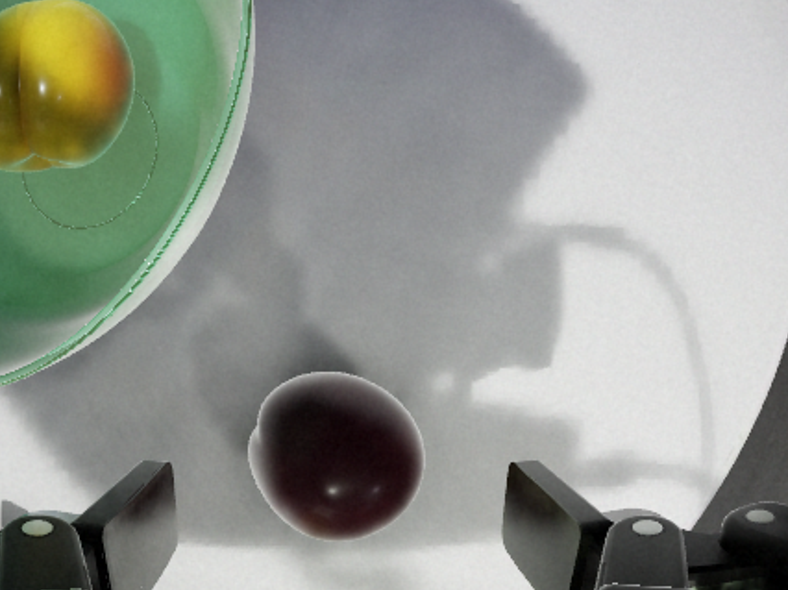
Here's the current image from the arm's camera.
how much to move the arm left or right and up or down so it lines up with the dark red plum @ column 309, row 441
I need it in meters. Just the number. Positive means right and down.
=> -0.008, -0.007
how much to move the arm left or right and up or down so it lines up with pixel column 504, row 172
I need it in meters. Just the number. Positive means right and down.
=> 0.058, -0.085
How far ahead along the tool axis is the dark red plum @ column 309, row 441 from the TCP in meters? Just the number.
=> 0.016
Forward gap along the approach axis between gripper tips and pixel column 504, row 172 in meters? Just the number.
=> 0.061
